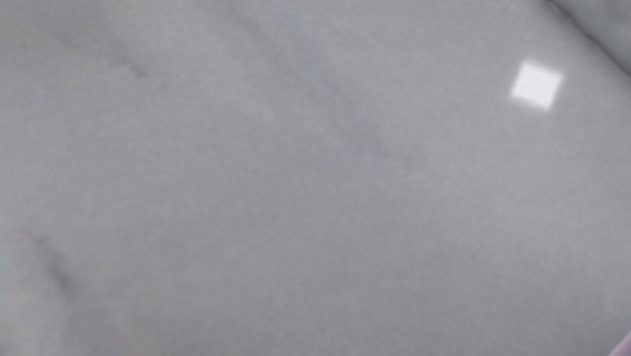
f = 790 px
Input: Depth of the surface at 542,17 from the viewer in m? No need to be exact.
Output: about 0.28 m
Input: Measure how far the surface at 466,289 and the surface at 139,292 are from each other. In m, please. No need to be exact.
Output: about 0.08 m
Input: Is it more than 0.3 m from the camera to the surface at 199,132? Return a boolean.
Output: false
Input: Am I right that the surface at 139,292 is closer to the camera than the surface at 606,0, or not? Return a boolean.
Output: true
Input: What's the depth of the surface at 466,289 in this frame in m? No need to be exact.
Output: about 0.21 m
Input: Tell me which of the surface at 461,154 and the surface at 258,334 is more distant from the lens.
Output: the surface at 461,154
